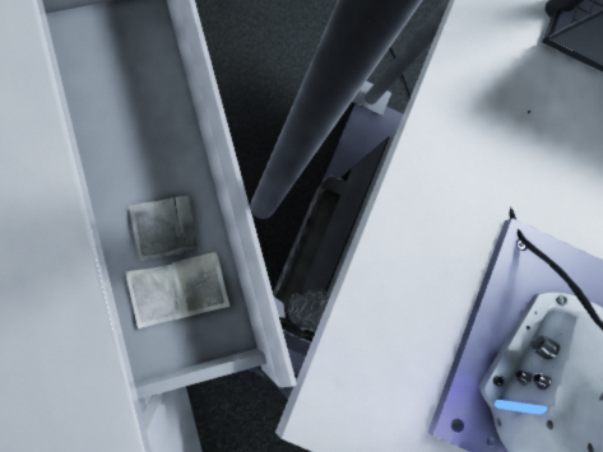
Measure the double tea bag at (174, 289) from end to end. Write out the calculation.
Actual size ≈ 12.4 cm
Endpoints: (131, 300), (222, 279)
Apparent size = sqrt((222 - 131)^2 + (300 - 279)^2) = 93 px
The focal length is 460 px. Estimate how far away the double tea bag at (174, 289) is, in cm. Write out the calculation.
Distance = focal length * actual size / apparent size = 460 * 12.4 / 93 = 61.3 cm
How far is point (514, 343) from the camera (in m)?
0.580
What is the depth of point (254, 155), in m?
1.381
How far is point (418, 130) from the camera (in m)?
0.620
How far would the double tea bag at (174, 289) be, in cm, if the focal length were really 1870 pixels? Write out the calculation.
Distance = focal length * actual size / apparent size = 1870 * 12.4 / 93 = 249.3 cm
